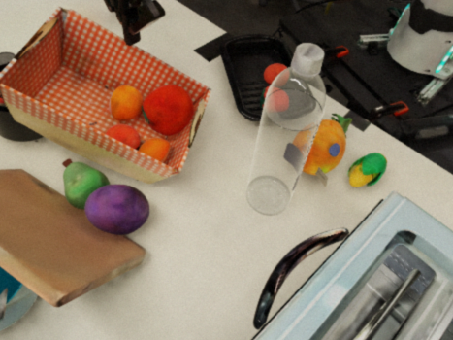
<question>Hey, how wide's the clear water bottle at (290, 129)?
(A) 5.6 inches
(B) 2.8 inches
(C) 2.0 inches
(D) 3.9 inches</question>
<answer>(B)</answer>
<question>Which is farther out, the orange toy fruit at (121, 99) or the brown cardboard box?
(A) the brown cardboard box
(B) the orange toy fruit</question>
<answer>(B)</answer>
